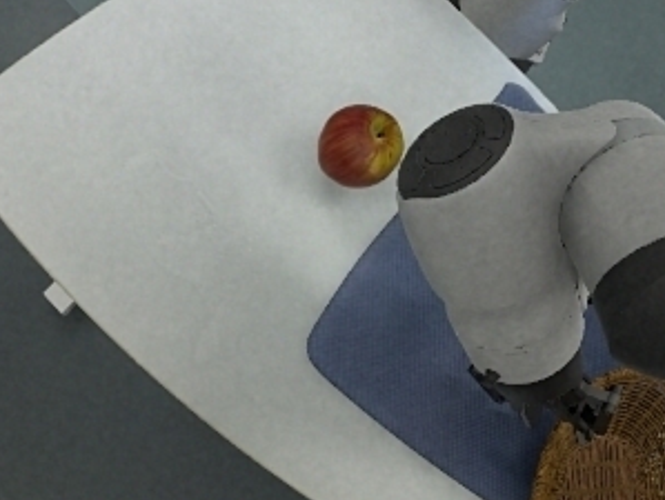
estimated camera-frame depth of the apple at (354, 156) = 46 centimetres
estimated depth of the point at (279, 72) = 53 centimetres
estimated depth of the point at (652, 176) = 23 centimetres
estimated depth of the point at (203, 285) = 46 centimetres
